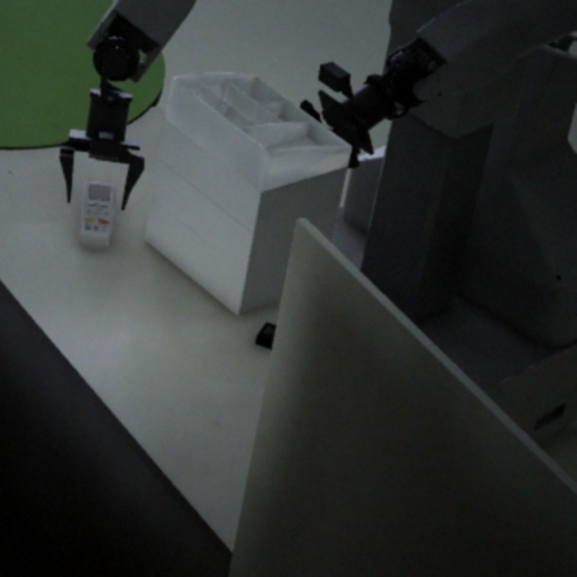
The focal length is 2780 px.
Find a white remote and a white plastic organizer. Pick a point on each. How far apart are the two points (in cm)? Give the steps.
White remote: at (101, 215), depth ≈ 399.4 cm
White plastic organizer: at (226, 148), depth ≈ 378.9 cm
Gap across the image ≈ 19.7 cm
Depth gap = 399.4 − 378.9 = 20.5 cm
Total distance = √(gap across the image² + depth gap²) = √(19.7² + 20.5²) = 28.4 cm
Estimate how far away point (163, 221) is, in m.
3.95
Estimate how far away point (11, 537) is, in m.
4.00
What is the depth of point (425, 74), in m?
3.98
